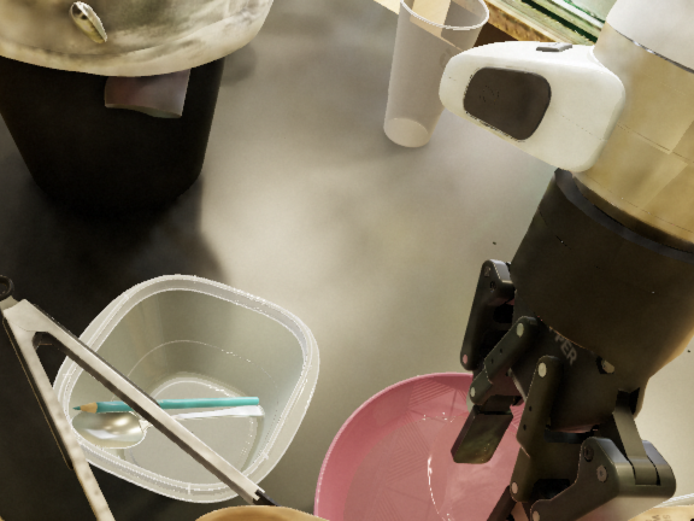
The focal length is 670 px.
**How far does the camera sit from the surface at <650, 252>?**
Around 21.9 cm.

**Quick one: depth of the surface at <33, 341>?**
Around 45.4 cm.

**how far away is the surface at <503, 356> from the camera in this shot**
Around 30.4 cm.

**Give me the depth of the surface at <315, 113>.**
Around 82.3 cm.

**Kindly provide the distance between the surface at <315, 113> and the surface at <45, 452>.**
Around 49.1 cm.

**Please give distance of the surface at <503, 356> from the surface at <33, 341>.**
Around 32.0 cm.

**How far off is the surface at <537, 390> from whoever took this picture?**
Around 27.4 cm.

